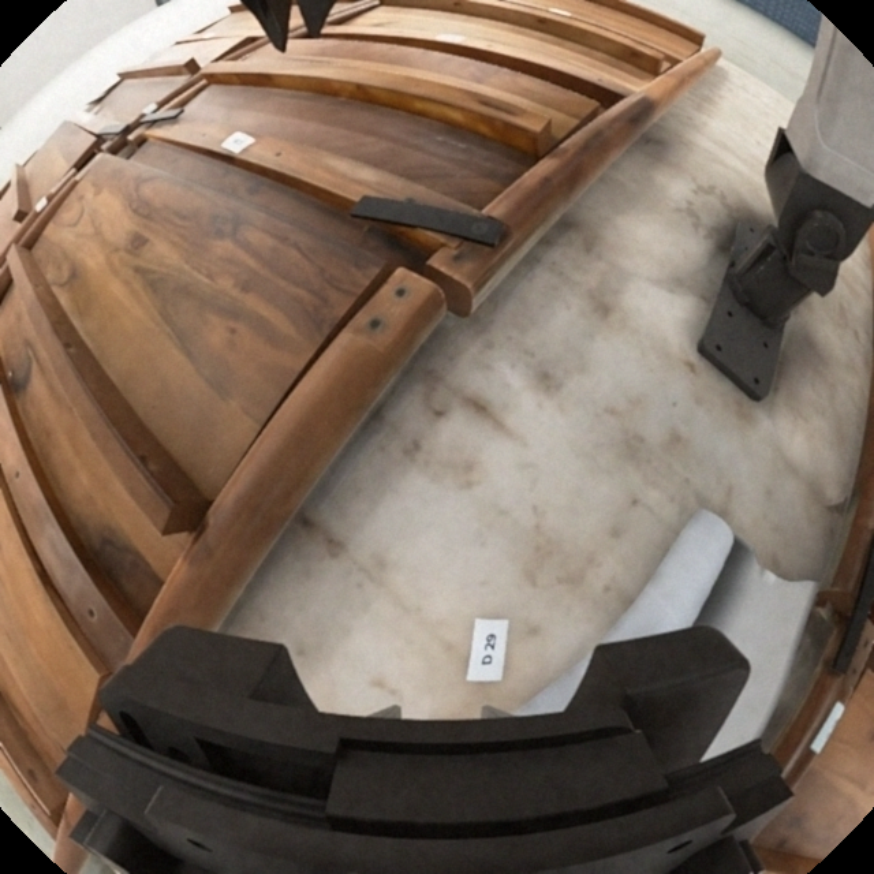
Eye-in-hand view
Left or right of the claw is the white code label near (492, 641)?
Right.
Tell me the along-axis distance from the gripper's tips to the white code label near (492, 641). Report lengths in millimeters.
70 millimeters.
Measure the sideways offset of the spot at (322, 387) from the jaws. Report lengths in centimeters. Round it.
Left 6 centimeters.
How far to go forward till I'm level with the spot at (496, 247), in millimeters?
132 millimeters.
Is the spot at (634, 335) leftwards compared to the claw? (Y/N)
N.
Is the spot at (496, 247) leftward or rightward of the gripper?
Right.
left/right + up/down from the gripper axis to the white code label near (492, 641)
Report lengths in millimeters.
Right 28 millimeters, down 19 millimeters.
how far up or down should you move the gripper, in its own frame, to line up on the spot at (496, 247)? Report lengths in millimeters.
Up 202 millimeters.
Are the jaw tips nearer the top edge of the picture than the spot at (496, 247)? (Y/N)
N.
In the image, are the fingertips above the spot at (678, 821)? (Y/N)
Y.
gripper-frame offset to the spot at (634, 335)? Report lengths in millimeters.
Right 135 millimeters, up 154 millimeters, forward 152 millimeters.
